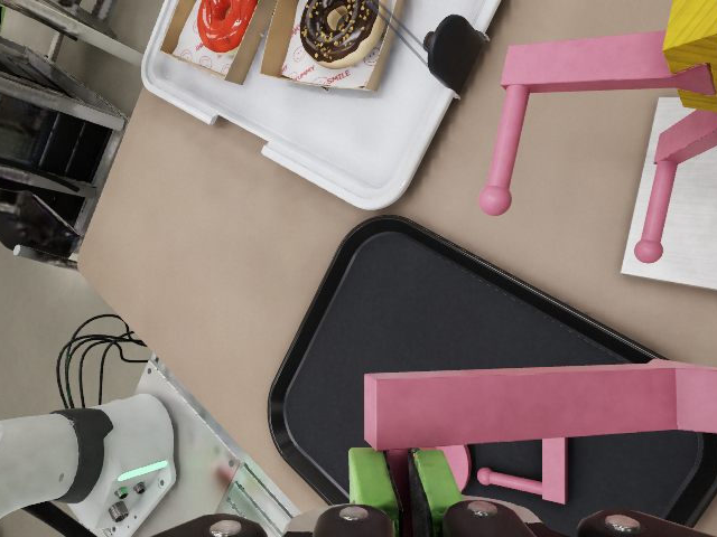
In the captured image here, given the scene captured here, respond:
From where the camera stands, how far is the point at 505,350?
1.432 feet

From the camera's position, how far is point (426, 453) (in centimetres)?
12.1

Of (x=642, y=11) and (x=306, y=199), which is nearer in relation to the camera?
(x=642, y=11)

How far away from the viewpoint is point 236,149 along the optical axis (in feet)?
2.097

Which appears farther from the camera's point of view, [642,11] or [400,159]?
[400,159]

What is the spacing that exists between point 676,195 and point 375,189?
0.240 m

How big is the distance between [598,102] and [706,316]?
176mm

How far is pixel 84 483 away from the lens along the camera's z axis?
27.89 inches

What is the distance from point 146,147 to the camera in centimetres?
74.0

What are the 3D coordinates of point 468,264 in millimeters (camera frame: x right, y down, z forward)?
(93, -3, 456)

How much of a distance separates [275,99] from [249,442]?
38.0 cm

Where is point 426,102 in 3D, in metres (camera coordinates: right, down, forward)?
(0.062, -0.154, 0.500)

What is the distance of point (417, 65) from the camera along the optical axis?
51.0 centimetres

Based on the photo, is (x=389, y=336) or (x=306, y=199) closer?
(x=389, y=336)

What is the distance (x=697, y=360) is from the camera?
0.368 metres

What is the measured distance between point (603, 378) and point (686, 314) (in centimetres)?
28.9

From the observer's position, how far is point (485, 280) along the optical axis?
0.451 m
